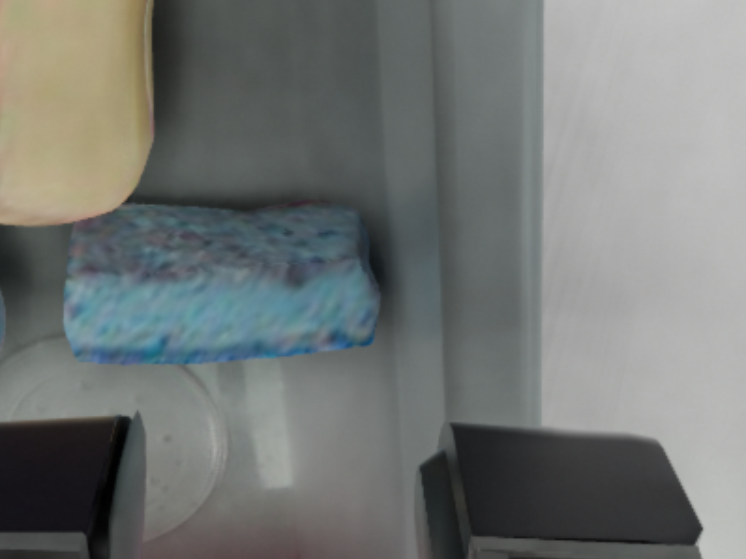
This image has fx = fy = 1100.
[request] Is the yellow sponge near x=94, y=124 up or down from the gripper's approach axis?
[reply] up
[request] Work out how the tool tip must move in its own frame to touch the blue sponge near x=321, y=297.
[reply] 0.9 cm right, 1.8 cm down, 7.4 cm forward
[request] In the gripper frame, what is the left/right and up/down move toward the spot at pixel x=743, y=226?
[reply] 7.5 cm right, 1.7 cm up
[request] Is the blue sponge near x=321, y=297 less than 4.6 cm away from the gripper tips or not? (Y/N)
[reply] N
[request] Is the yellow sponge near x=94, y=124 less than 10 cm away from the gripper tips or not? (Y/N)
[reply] Y
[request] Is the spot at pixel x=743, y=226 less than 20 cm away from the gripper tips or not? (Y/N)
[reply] Y
